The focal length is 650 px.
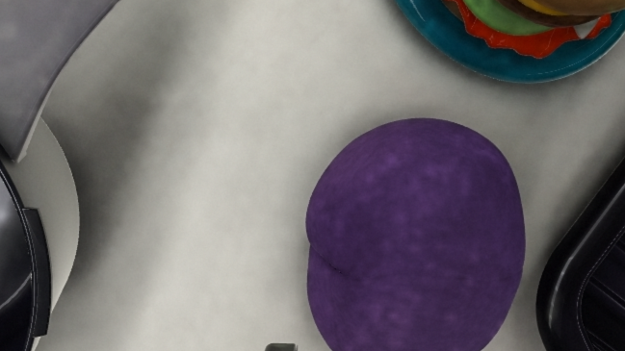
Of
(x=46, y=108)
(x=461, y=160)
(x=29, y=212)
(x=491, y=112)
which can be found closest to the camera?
(x=29, y=212)

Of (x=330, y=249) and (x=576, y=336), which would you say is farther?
(x=576, y=336)

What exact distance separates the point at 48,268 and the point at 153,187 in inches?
3.26

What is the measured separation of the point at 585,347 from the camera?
8.91 inches

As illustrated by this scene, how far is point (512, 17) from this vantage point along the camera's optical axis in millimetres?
202

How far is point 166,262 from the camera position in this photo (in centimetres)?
23.2

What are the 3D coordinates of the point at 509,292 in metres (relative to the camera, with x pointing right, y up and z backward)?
(0.059, -0.035, -0.194)

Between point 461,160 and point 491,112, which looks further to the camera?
point 491,112

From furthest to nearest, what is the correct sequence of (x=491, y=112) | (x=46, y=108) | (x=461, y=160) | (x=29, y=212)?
(x=491, y=112) → (x=46, y=108) → (x=461, y=160) → (x=29, y=212)

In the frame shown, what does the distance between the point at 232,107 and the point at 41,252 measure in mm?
96

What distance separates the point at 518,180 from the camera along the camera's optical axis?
24.6 cm

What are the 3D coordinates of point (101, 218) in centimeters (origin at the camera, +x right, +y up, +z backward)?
(-7.2, -1.5, -22.6)

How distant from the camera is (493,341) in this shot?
10.07 inches

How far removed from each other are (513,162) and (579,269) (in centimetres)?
4.7

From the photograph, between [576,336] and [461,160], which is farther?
[576,336]

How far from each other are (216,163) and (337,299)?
2.64 inches

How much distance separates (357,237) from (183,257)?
0.074 metres

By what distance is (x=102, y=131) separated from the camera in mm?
222

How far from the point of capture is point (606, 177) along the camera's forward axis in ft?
0.826

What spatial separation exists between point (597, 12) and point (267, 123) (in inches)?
4.35

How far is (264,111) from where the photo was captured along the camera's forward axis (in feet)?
0.749

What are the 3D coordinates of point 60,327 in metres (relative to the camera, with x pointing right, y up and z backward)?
(-0.088, -0.053, -0.230)

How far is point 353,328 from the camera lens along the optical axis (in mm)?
197
